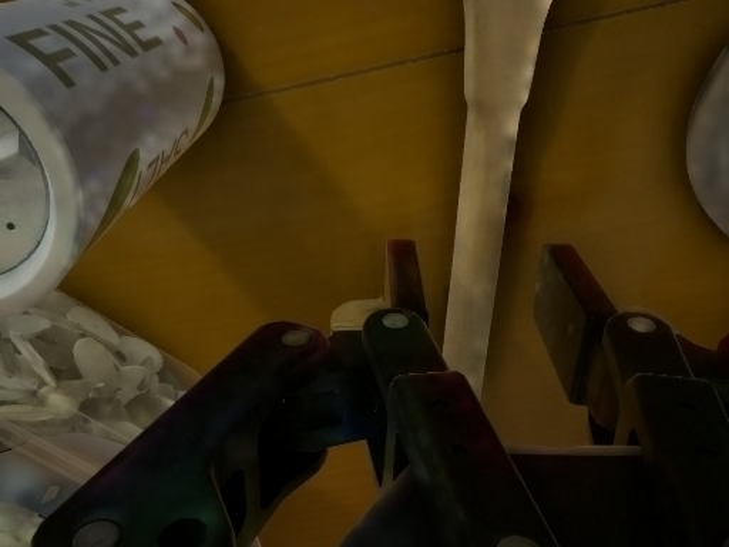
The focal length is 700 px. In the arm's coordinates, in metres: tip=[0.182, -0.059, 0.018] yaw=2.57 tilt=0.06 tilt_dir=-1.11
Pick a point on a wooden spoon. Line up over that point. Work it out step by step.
Wooden spoon: at (491, 84)
Going straight down, the gripper lands at: (469, 261)
Gap right in the picture ≈ 0.000 m
Gap up in the picture ≈ 0.045 m
Picture right, in the arm's axes = (cos(yaw), sin(yaw)) = (cos(2.57), sin(2.57)) = (-0.841, 0.541)
Picture up, in the arm's axes = (-sin(yaw), cos(yaw)) = (-0.541, -0.841)
Move = gap right · picture right + gap up · picture up = 0.000 · (-0.841, 0.541) + 0.045 · (-0.541, -0.841) = (-0.024, -0.038) m
Goal = tip + move = (0.182, -0.059) + (-0.024, -0.038) = (0.158, -0.097) m
Distance to move = √((-0.024)² + (-0.038)²) = 0.045 m
Lined up before the move (within 0.02 m)? 0.045 ≥ 0.02, so no
